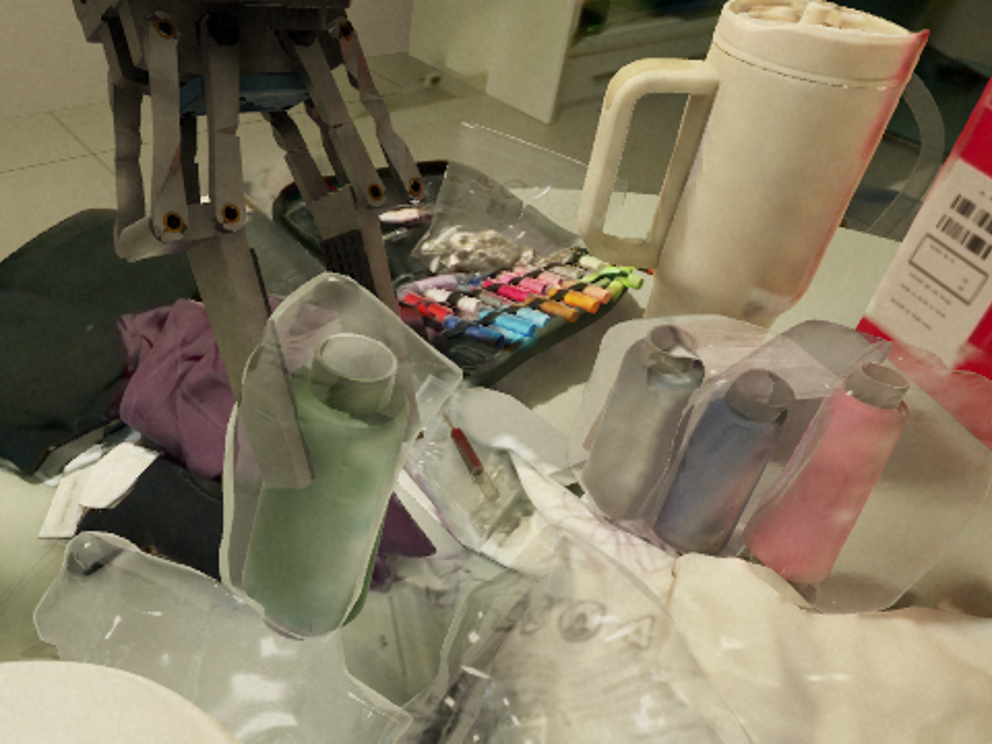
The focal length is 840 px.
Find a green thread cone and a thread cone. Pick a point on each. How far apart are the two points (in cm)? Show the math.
Green thread cone: at (277, 552), depth ≈ 27.1 cm
Thread cone: at (635, 418), depth ≈ 44.0 cm
Offset across the image ≈ 16.8 cm
Depth offset = 44.0 - 27.1 = 16.9 cm
Distance = √(offset across the image² + depth offset²) = √(16.8² + 16.9²) = 23.8 cm
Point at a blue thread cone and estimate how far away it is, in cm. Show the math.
Pixel: (726, 461)
Opposite edges: (665, 545), (824, 320)
Apparent size = √((824 - 665)² + (545 - 320)²) = 276 px
True size ≈ 14.8 cm
Depth = focal length · true size / apparent size = 840 · 14.8 / 276 = 45.0 cm
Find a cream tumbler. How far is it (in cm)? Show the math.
Pixel: (798, 143)
Opposite edges: (591, 160), (842, 215)
Apparent size = √((842 - 591)² + (215 - 160)²) = 257 px
True size ≈ 14.7 cm
Depth = focal length · true size / apparent size = 840 · 14.7 / 257 = 48.0 cm
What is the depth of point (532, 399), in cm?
61.5
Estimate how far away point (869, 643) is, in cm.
40.6
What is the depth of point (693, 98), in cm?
49.1
